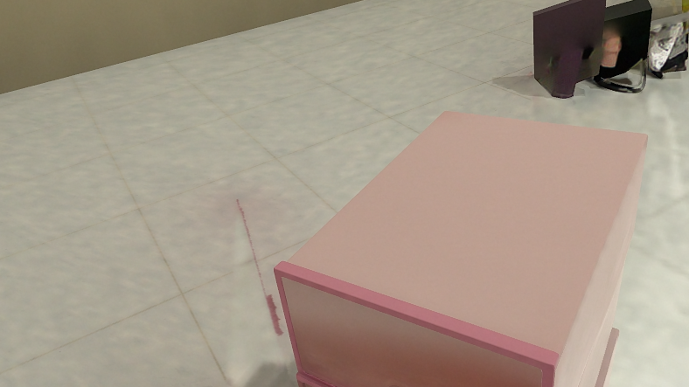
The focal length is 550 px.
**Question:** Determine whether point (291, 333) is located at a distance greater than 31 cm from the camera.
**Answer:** Yes

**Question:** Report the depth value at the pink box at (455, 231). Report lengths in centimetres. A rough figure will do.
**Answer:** 42 cm

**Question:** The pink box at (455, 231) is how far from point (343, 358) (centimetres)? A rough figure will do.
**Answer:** 13 cm

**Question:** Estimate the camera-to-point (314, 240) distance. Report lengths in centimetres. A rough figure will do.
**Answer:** 44 cm

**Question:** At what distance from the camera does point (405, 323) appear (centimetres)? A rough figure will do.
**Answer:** 36 cm

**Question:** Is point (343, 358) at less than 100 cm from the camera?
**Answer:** Yes

